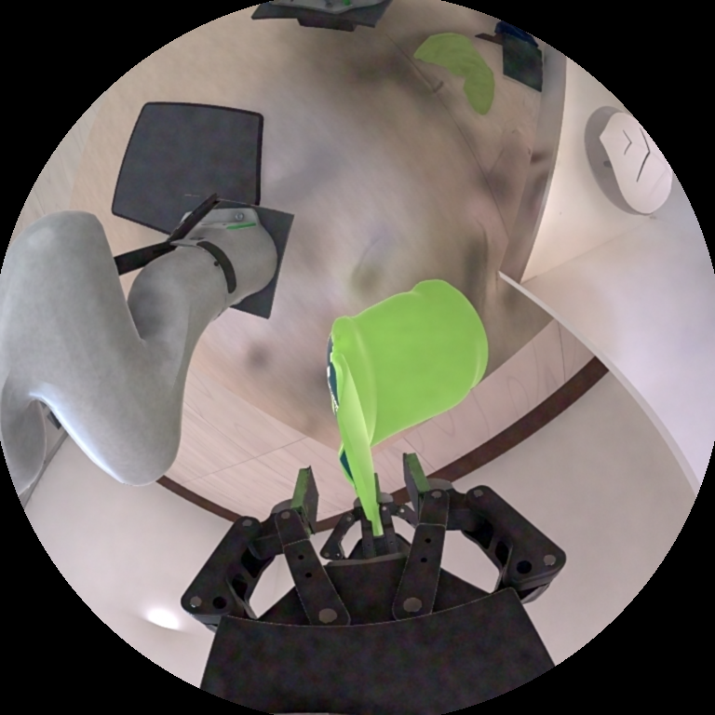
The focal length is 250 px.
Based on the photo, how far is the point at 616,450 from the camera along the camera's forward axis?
1.336 feet

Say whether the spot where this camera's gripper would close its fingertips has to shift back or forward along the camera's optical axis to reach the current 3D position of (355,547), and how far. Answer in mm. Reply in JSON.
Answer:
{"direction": "forward", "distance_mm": 64}

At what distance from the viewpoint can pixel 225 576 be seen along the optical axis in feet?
0.202

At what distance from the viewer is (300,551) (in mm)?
73

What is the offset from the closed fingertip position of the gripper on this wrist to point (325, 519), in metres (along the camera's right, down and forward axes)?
(-0.198, 0.925, 1.175)

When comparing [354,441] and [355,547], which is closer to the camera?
[354,441]

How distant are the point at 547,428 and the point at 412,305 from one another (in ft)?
2.293

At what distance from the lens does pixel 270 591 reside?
1173 millimetres

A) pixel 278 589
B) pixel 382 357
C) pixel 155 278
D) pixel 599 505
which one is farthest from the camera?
pixel 278 589

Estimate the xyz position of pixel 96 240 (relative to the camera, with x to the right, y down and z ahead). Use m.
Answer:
(-0.176, -0.079, 0.091)

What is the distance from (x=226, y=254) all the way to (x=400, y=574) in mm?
354

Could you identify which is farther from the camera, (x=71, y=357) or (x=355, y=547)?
(x=355, y=547)

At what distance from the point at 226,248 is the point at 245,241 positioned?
4.6cm

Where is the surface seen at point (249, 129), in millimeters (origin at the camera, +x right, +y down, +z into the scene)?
(-222, -465, 333)

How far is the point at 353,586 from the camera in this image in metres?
0.061

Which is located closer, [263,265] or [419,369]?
[419,369]

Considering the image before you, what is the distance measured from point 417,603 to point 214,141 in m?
0.690

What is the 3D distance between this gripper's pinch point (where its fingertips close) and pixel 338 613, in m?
0.102

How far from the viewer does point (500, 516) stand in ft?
0.252

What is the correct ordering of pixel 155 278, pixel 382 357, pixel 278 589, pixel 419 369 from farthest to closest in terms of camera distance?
pixel 278 589
pixel 419 369
pixel 382 357
pixel 155 278

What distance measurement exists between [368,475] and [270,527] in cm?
13.6

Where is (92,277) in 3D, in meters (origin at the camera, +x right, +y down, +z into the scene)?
(-0.170, -0.051, 0.092)

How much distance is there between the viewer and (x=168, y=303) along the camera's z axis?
7.61 inches

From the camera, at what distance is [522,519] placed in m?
0.071

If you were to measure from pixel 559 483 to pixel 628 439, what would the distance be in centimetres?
25.5

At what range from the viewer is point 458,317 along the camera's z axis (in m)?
0.413

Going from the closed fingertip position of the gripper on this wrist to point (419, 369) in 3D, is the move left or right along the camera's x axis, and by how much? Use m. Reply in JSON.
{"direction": "right", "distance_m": 0.085}
